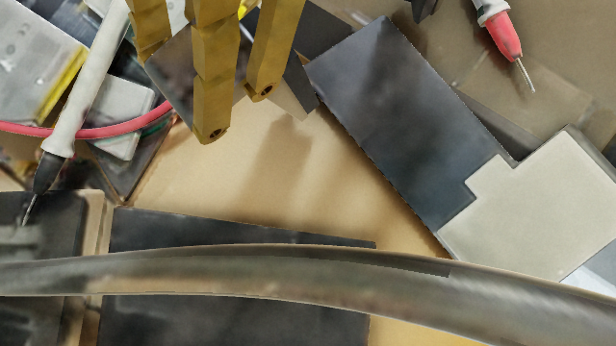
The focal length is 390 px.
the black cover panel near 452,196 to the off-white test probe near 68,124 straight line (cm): 18.6
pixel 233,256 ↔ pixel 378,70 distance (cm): 12.0
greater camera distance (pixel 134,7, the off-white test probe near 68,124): off-white test probe near 68,124
